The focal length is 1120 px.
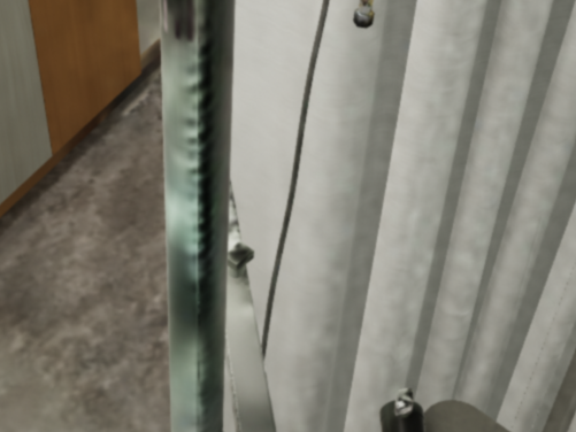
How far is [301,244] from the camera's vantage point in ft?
4.322

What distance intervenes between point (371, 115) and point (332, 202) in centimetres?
10.9

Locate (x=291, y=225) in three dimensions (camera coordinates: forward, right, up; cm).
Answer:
(131.3, 0.4, -1.1)

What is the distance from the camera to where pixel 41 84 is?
229.9 cm

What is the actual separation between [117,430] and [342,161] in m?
1.109

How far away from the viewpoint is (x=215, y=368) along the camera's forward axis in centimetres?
53.9

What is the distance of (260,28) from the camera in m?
1.166

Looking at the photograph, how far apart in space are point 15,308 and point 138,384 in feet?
1.062

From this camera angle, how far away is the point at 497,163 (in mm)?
1140

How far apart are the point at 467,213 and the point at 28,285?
1385 mm

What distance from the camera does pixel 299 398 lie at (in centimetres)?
152.4

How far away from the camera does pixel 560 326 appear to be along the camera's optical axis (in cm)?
125.7

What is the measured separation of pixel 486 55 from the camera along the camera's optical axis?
3.809 ft

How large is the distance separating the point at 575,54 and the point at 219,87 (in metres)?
0.697

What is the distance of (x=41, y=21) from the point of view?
7.216 feet

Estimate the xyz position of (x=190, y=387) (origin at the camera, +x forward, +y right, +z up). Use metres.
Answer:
(0.544, -0.047, -0.083)

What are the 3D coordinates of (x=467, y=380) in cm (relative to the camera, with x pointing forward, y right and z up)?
(142.3, 22.2, -20.4)
